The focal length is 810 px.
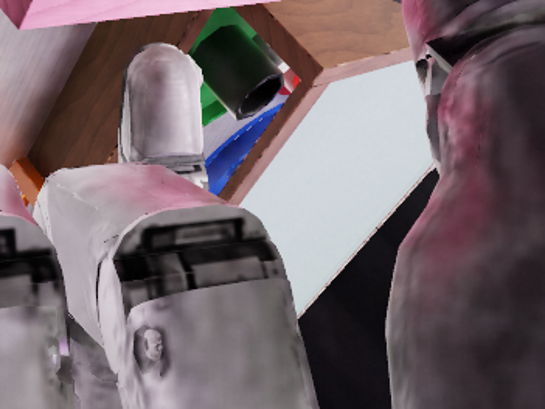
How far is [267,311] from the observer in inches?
2.72

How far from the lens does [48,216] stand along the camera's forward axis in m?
0.095

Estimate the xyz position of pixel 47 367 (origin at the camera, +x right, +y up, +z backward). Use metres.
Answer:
(-0.015, -0.010, -0.056)

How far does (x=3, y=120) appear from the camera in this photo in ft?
0.694

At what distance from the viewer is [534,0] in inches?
3.15

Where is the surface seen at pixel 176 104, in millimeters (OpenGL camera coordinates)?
(-17, 18, -149)

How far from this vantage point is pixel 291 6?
0.179m

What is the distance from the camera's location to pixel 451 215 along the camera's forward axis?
0.061 m

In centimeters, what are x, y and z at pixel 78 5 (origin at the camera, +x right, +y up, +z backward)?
(-2.8, 2.9, -11.7)

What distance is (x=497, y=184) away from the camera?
0.060m

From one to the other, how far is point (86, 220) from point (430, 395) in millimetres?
43

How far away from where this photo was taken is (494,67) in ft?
0.241

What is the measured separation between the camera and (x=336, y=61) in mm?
173
